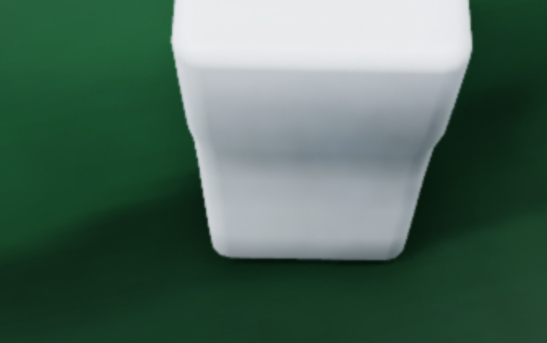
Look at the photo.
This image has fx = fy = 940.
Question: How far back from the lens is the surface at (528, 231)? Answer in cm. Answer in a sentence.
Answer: Measured from the camera, the surface at (528, 231) is 15.8 cm away.

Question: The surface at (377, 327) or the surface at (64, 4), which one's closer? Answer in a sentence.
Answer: Between the surface at (377, 327) and the surface at (64, 4), the nearer to the camera turns out to be the surface at (377, 327).

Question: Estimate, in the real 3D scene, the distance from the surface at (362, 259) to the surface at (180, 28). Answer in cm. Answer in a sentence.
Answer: The surface at (362, 259) and the surface at (180, 28) sit about 6.5 cm from each other.

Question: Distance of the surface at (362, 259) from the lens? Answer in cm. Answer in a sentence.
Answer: The camera's distance to the surface at (362, 259) comes out to 15.4 cm.

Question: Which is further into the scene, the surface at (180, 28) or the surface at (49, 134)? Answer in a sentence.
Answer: Comparing how far the surface at (180, 28) and the surface at (49, 134) are from the camera, the farther is the surface at (49, 134).

